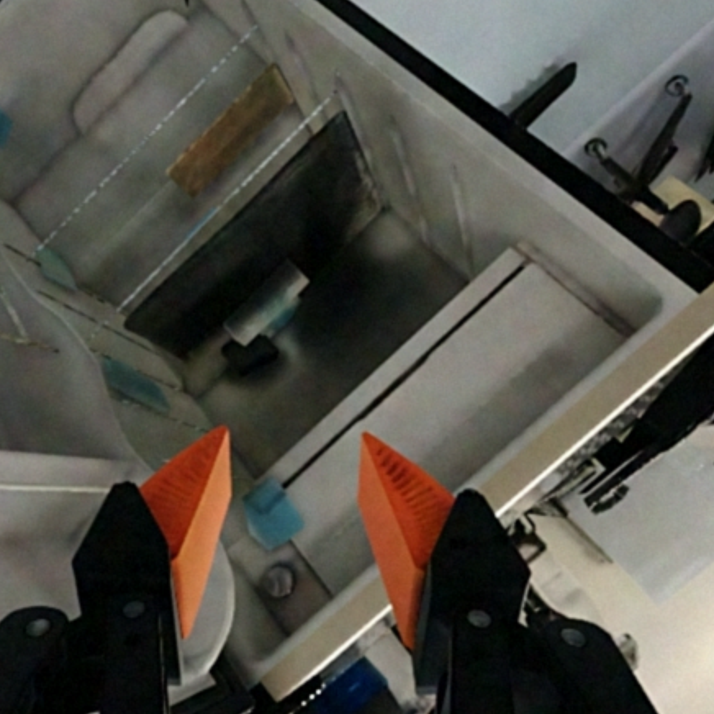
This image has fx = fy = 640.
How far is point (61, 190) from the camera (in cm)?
90.4
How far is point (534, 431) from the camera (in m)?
0.44
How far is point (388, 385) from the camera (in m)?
0.58
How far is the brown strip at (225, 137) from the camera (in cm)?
81.0
